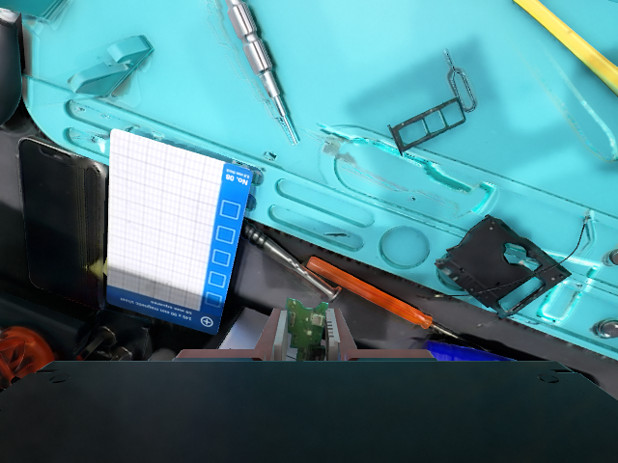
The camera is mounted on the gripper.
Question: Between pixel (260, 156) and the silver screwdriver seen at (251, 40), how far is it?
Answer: approx 7.0 cm

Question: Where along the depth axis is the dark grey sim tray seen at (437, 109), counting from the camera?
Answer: Depth: 22.7 cm.

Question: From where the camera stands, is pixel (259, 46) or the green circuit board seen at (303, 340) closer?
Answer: Looks like the green circuit board seen at (303, 340).

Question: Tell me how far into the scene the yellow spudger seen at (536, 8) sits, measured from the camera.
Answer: Its depth is about 19.6 cm.

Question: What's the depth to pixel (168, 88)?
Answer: Depth: 25.8 cm.

